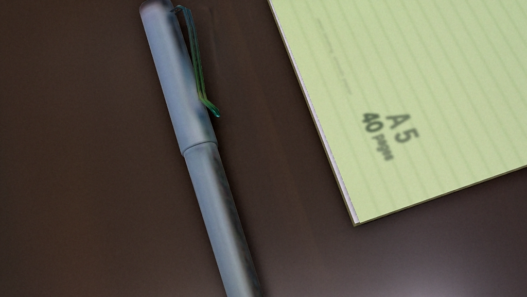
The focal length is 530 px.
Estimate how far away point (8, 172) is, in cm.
20.0
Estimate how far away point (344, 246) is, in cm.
18.1
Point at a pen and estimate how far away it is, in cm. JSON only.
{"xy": [216, 188], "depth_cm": 17.8}
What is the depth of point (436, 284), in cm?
17.4
